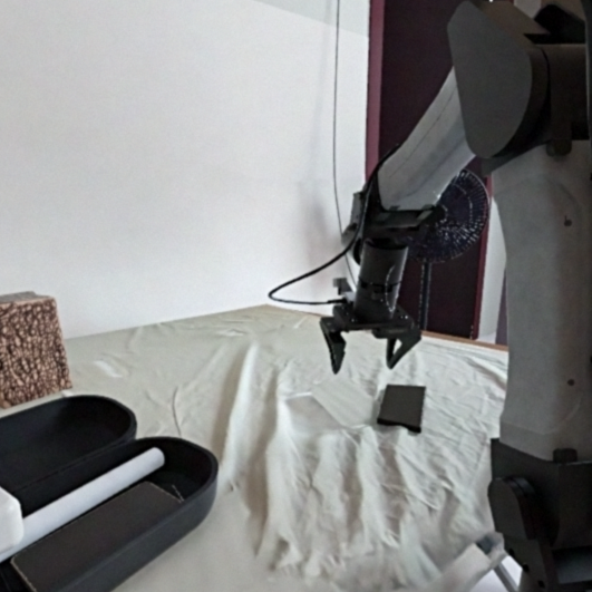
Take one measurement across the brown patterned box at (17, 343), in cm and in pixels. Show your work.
Physical size ≈ 22.0 cm
Edges: (5, 294), (32, 400)
Apparent size = √((32 - 5)² + (400 - 294)²) = 109 px
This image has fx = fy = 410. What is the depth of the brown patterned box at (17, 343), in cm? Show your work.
Distance = focal length × physical size / apparent size = 410 × 22.0 / 109 = 82.8 cm
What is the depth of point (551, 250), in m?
0.253
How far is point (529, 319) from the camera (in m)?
0.273
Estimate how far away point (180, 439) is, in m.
0.551
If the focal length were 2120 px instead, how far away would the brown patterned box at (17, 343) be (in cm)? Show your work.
Distance = focal length × physical size / apparent size = 2120 × 22.0 / 109 = 427.9 cm
